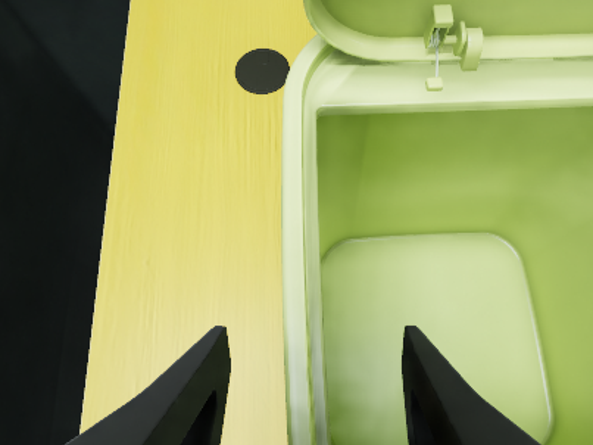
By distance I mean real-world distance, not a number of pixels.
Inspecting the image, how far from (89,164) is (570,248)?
976 mm

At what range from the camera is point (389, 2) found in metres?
0.168

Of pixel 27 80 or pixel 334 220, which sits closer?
pixel 334 220

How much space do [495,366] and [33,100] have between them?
2.772 ft

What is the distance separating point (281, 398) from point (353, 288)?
0.110 meters

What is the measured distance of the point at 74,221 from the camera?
1.024 meters

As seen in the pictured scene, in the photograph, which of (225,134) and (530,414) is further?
(225,134)

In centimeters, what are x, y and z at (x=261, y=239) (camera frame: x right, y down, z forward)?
(-3.2, 1.5, 46.4)

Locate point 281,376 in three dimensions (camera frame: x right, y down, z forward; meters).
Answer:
(-0.011, 0.129, 0.425)

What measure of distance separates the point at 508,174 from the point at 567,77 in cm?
15.9

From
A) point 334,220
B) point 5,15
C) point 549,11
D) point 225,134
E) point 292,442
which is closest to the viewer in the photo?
point 292,442

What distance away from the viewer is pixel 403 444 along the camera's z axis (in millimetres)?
399

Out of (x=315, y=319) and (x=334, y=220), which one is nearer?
(x=315, y=319)

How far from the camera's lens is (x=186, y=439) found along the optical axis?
11.0 cm

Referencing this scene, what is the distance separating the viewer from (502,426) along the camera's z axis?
0.249 ft

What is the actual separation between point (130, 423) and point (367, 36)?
15.7 centimetres

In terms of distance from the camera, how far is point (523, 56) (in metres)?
0.188

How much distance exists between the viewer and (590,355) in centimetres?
34.1

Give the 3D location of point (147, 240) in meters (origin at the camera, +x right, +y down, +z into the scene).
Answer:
(-0.136, 0.016, 0.469)

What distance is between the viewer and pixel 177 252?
46.4 cm

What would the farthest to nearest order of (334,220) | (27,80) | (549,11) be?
(27,80) → (334,220) → (549,11)

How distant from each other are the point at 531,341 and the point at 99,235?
3.151 ft

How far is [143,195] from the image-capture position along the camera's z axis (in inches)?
19.08
